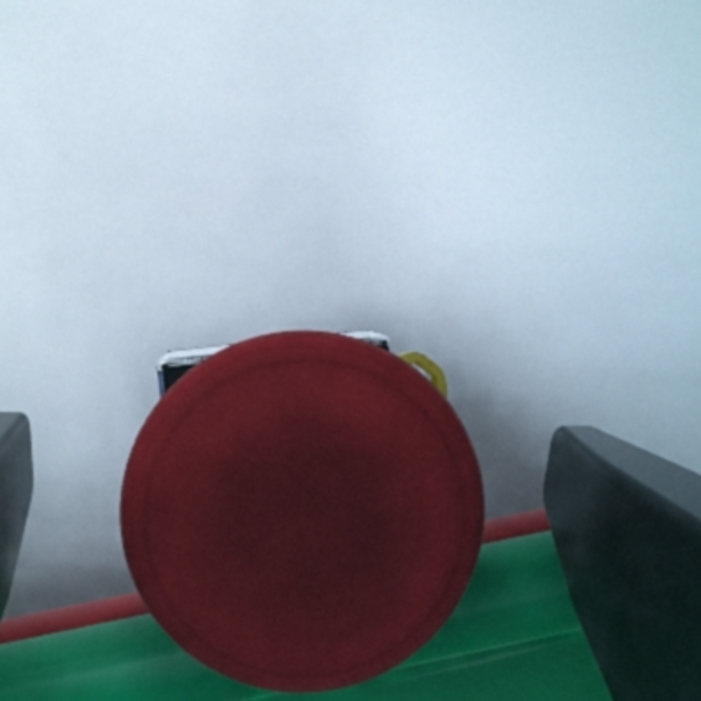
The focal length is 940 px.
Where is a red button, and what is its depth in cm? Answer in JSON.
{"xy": [361, 533], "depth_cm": 9.3}
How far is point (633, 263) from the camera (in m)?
0.170
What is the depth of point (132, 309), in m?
0.167
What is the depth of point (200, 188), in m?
0.166
